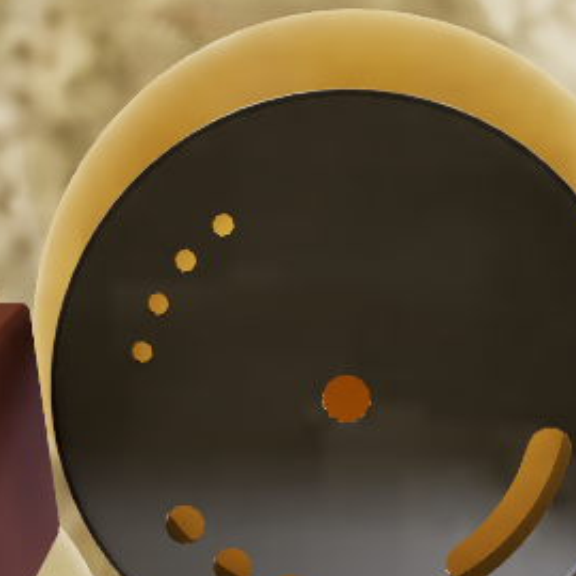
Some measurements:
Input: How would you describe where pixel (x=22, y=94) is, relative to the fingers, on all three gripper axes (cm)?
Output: Expressed in the hand's own frame, the displacement to pixel (x=22, y=94) is 5.5 cm to the left, 1.4 cm up and 9.5 cm forward.
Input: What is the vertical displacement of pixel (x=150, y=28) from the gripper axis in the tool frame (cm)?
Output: In the eye-in-hand camera, the up/down gap between the gripper's aim and pixel (x=150, y=28) is 2.4 cm up.
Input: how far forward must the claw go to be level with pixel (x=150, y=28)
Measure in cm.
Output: Measured along the approach axis, the fingertips are short of pixel (x=150, y=28) by 9.9 cm.
